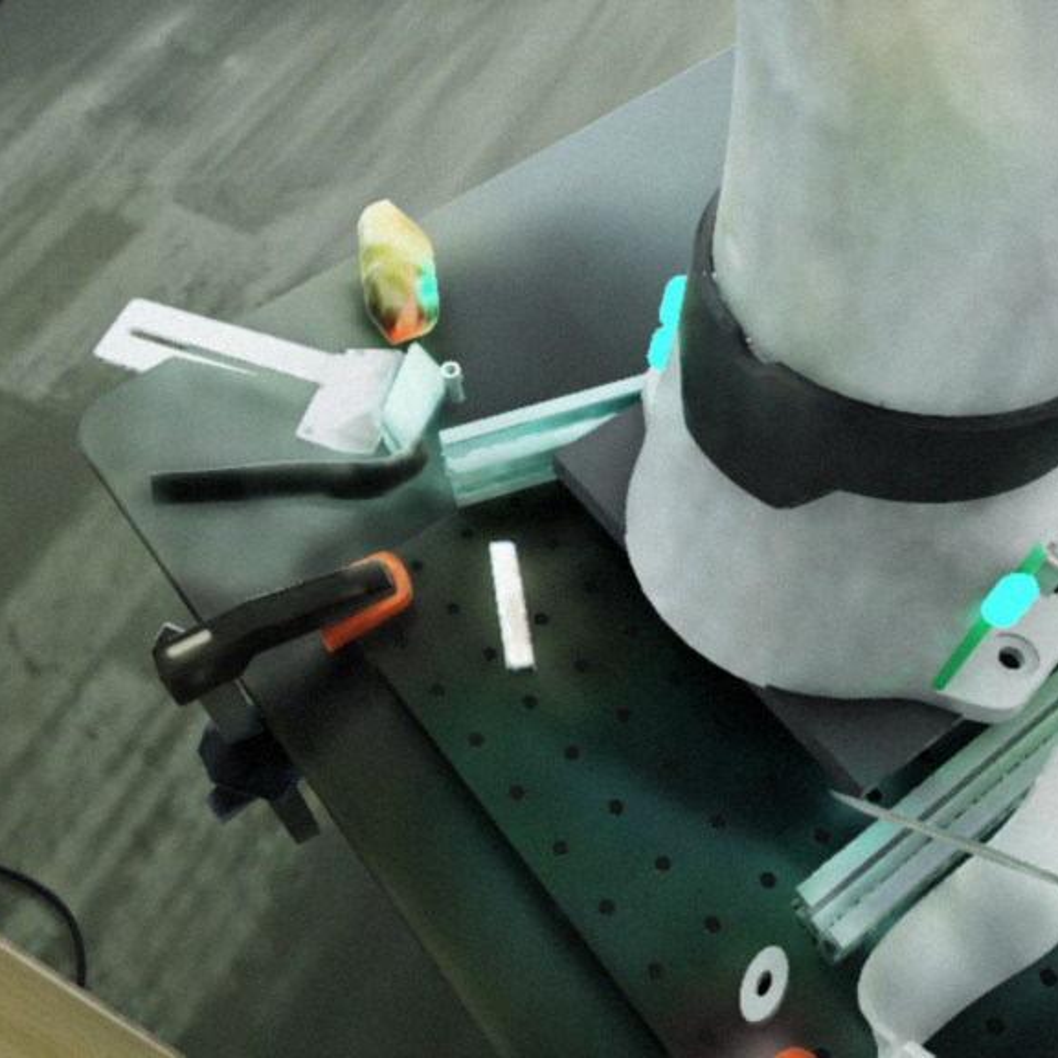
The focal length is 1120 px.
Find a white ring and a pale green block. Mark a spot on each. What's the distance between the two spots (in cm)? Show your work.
White ring: at (763, 965), depth ≈ 36.8 cm
Pale green block: at (412, 386), depth ≈ 50.2 cm
Gap in the image plane ≈ 24.0 cm
Depth gap = 50.2 - 36.8 = 13.4 cm
Distance = √(gap in the image plane² + depth gap²) = √(24.0² + 13.4²) = 27.5 cm
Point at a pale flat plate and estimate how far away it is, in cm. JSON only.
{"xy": [351, 423], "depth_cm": 51.6}
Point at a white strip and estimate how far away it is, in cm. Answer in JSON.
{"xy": [515, 625], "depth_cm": 44.2}
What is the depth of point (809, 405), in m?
0.285
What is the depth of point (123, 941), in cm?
110.4
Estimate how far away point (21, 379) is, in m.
1.505
